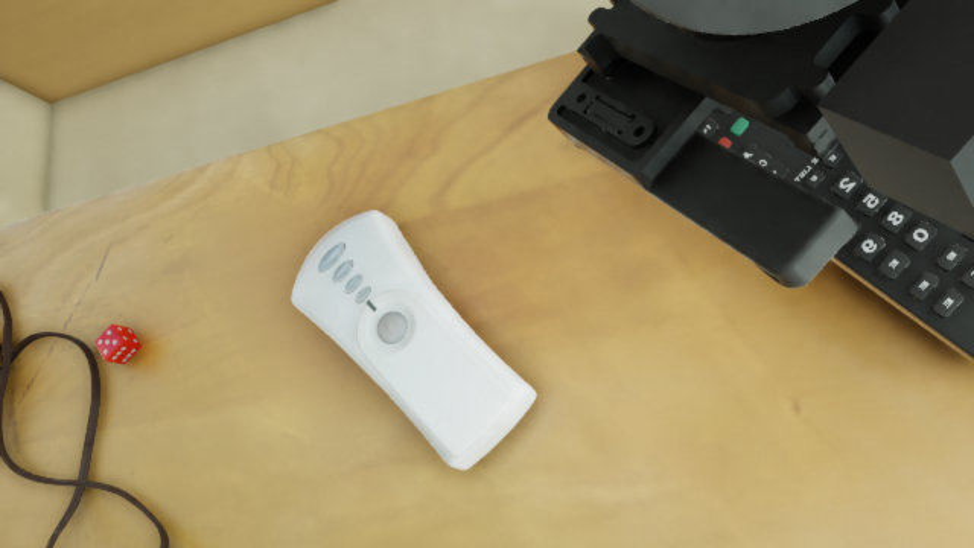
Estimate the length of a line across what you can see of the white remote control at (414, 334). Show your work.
Physical size ≈ 4.8 cm
Edges: (371, 377), (448, 302)
Size in the image = sqrt((448 - 371)^2 + (377 - 302)^2) = 107 px
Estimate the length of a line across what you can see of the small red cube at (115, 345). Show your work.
Physical size ≈ 2.2 cm
Edges: (103, 358), (132, 329)
Size in the image = sqrt((132 - 103)^2 + (358 - 329)^2) = 41 px
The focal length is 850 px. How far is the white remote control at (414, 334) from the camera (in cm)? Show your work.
Distance = focal length * physical size / size in the image = 850 * 4.8 / 107 = 38.1 cm
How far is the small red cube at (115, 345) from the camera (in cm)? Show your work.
Distance = focal length * physical size / size in the image = 850 * 2.2 / 41 = 45.6 cm
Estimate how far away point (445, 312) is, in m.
0.376
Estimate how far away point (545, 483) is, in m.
0.370
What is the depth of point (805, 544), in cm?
32.6
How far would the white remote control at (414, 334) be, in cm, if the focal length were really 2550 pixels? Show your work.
Distance = focal length * physical size / size in the image = 2550 * 4.8 / 107 = 114.4 cm
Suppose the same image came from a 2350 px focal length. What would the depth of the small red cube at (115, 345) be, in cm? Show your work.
Distance = focal length * physical size / size in the image = 2350 * 2.2 / 41 = 126.1 cm
